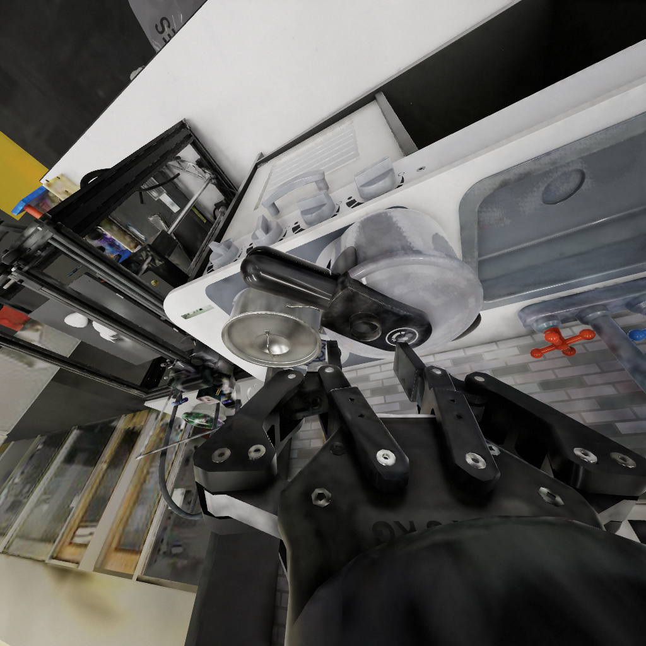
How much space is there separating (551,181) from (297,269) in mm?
312

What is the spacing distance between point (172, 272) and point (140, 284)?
3.38 inches

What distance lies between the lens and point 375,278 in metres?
0.172

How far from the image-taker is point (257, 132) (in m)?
0.610

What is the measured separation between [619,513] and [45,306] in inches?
29.70

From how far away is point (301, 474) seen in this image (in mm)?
70

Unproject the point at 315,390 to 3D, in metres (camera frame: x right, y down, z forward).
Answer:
(-0.004, 0.032, 0.116)

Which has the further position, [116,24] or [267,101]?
[116,24]

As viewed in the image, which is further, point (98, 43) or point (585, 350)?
point (98, 43)

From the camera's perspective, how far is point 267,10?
46.4cm

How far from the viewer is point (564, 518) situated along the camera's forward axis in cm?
3.8

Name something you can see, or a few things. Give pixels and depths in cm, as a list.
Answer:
- silver metal pot lid (301,346): 30.8 cm
- grey lid (388,286): 17.5 cm

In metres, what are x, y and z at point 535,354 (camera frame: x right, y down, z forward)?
(0.258, 0.039, 0.300)

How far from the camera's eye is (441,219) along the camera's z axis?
0.231 meters

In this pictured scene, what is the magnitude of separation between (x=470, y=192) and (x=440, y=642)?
26.0 cm

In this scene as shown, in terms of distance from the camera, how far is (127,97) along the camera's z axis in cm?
56.6

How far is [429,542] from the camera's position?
0.117ft

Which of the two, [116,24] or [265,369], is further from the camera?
[116,24]
